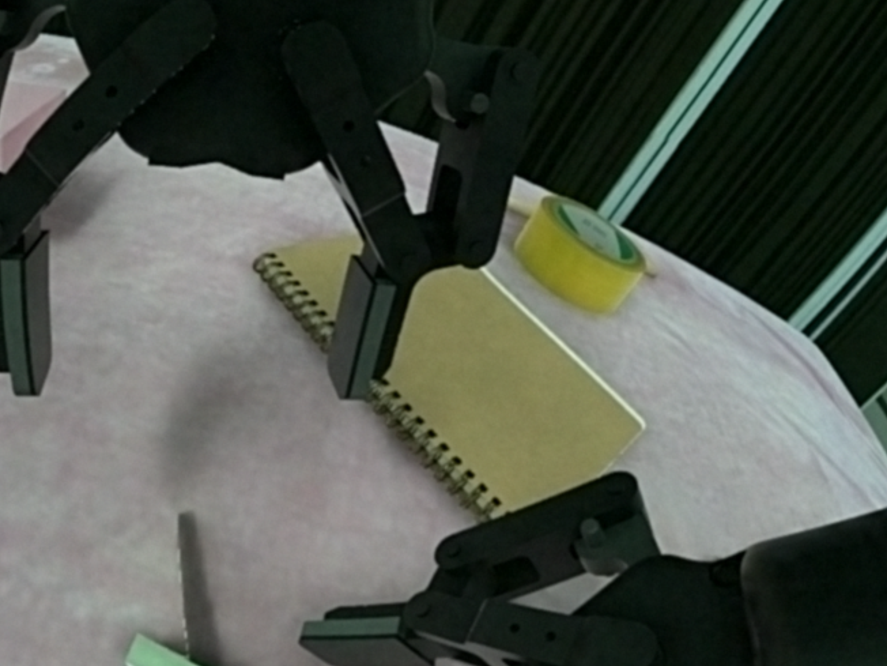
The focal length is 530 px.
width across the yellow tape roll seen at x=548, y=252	10 centimetres.
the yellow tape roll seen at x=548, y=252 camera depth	40 centimetres.
